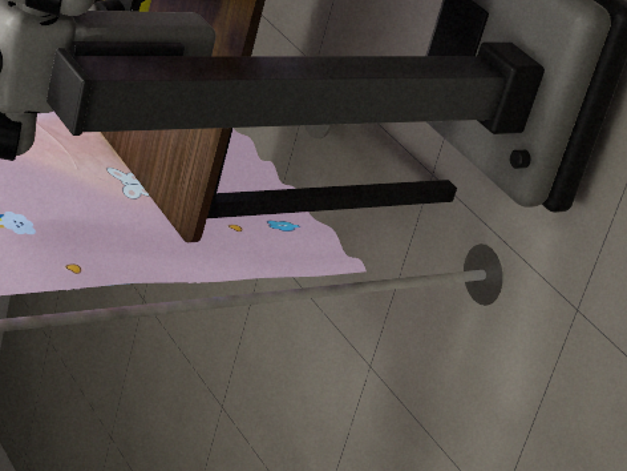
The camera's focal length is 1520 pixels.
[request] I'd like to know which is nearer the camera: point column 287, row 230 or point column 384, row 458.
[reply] The closer one is point column 287, row 230.
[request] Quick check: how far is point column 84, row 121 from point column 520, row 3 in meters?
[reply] 1.04 meters
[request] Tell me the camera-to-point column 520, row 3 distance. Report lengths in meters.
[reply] About 3.18 meters from the camera.
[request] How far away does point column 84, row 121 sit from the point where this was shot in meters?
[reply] The camera is 2.64 meters from point column 84, row 121.
